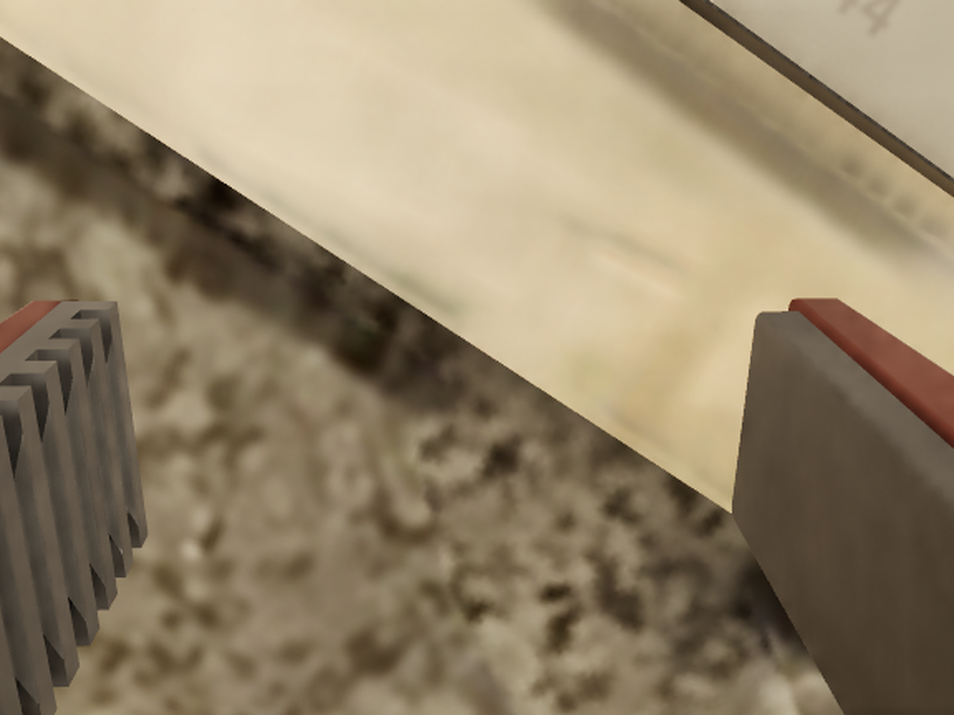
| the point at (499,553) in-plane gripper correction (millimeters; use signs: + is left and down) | [-9, 51] |
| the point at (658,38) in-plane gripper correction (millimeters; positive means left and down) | [-27, -26] |
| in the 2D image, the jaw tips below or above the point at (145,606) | above |
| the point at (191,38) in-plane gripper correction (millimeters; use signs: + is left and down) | [29, -26] |
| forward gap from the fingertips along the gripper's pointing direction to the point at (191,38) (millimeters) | 52 |
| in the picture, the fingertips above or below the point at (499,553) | above |
